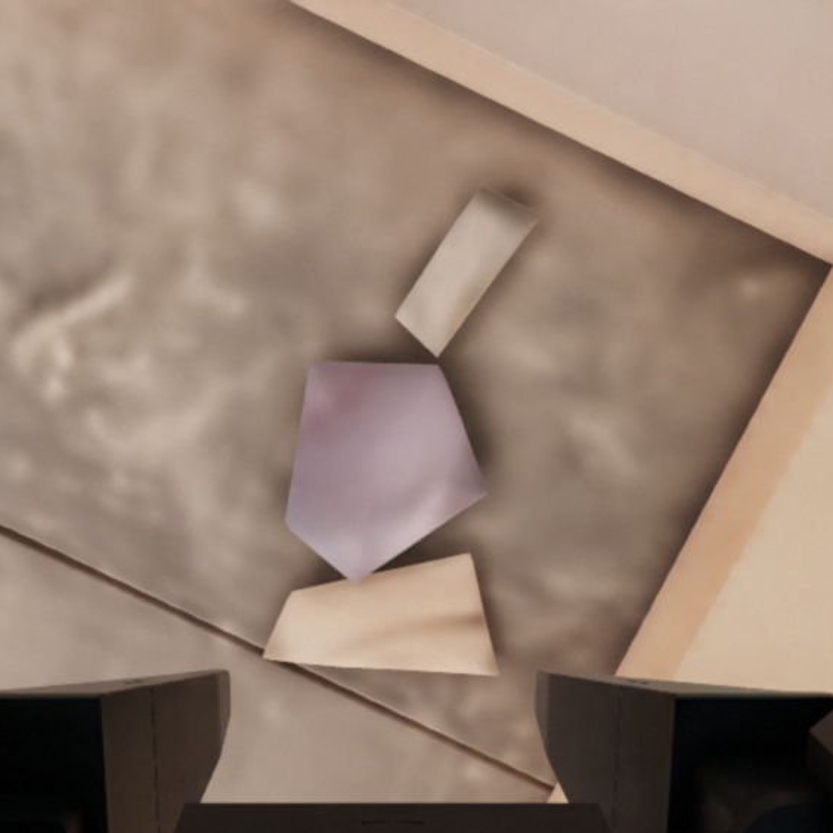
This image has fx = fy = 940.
How far must the arm move sideways so the gripper is aligned with the splinter at pixel (x=463, y=279)?
Answer:
Best guess: 0.7 inches to the right.
how far forward must the claw go to be level with the flat purple scrap
Answer:
0.7 inches in the pointing direction.
TCP to the tan chip, side/vertical/depth components?
Answer:
It's 0.0 inches to the right, 0.1 inches up and 0.9 inches forward.
Is the tool tip closer to the spot at pixel (x=333, y=502) or the spot at pixel (x=439, y=350)?
Answer:
Pretty sure it's the spot at pixel (x=333, y=502).
How big is the sideways gap from the hand to the spot at pixel (x=361, y=619), and which way?
Answer:
About 0.2 inches to the left.
The flat purple scrap: lateral and vertical shift needed to align the TCP?
Answer:
That's 0.1 inches to the left and 2.0 inches up.
